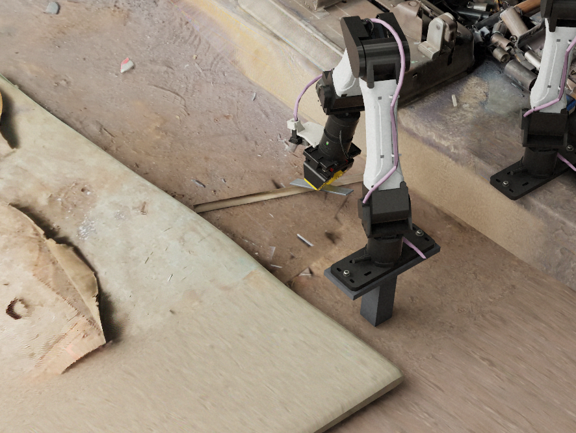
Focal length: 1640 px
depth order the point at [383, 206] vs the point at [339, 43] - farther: point at [339, 43]
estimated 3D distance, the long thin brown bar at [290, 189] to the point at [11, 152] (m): 0.6
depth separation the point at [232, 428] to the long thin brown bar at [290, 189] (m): 0.5
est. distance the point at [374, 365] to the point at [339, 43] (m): 0.7
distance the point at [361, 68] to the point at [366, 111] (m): 0.1
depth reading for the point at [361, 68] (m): 2.8
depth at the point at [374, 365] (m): 2.9
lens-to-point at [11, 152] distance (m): 3.2
